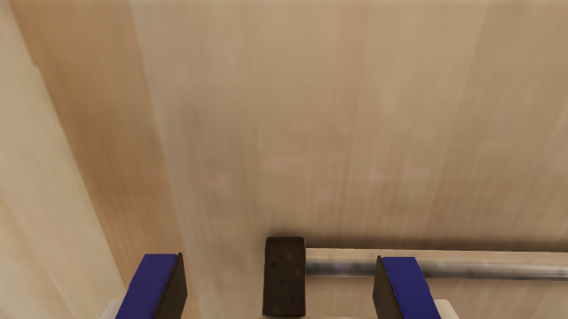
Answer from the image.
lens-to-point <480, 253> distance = 16.5 cm
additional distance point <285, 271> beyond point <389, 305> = 4.4 cm
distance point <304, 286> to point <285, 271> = 0.9 cm
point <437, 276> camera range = 16.4 cm
